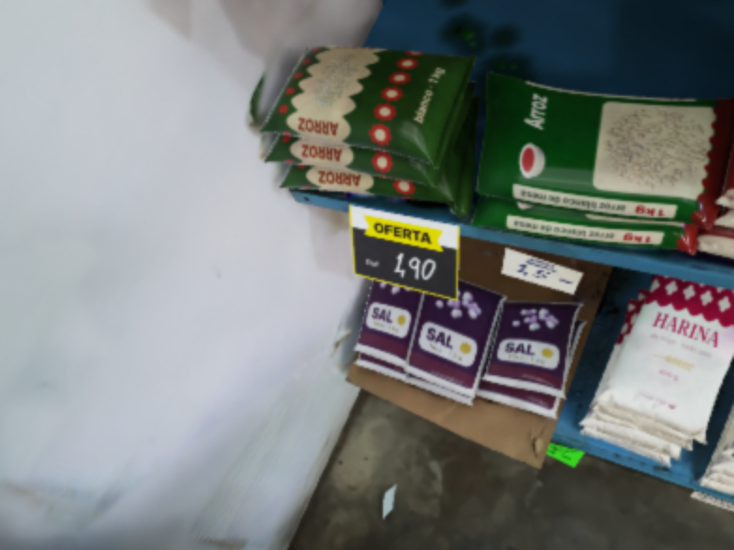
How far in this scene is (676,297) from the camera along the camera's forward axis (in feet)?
2.564

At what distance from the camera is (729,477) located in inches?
29.56

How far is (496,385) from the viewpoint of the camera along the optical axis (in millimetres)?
941

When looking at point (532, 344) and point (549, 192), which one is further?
point (532, 344)

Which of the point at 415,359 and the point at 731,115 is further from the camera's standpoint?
the point at 415,359

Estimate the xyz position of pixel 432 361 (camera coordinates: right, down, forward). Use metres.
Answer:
(0.115, 0.148, 0.959)

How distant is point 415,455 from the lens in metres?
1.125

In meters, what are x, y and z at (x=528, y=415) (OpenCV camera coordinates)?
(0.274, 0.237, 0.929)

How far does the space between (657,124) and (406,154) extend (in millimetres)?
254

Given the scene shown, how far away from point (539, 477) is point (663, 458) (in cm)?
26.9

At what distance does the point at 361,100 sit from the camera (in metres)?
0.652

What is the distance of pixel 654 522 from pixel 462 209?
710mm

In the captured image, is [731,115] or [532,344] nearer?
[731,115]

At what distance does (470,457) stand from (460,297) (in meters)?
0.336

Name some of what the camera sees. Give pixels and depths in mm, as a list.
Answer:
- flour bag (686, 370): 733 mm
- green rice bag (368, 94): 652 mm

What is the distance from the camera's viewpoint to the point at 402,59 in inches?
26.48

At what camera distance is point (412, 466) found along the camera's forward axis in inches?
43.91

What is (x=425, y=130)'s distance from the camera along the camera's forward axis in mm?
627
